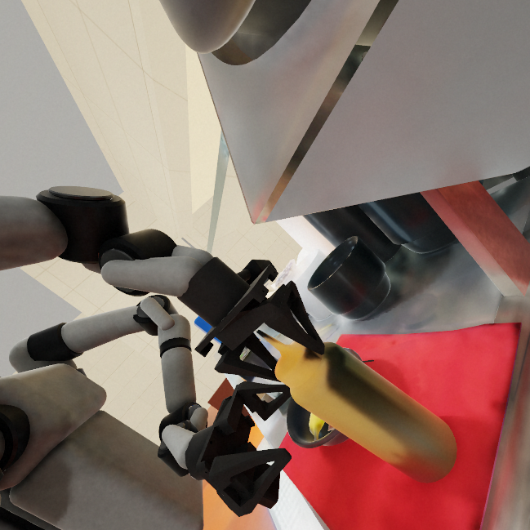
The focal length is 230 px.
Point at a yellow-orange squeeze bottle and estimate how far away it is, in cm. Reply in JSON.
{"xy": [358, 394], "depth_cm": 22.7}
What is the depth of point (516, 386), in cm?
26.5
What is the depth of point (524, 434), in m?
0.235
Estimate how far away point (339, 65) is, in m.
0.073
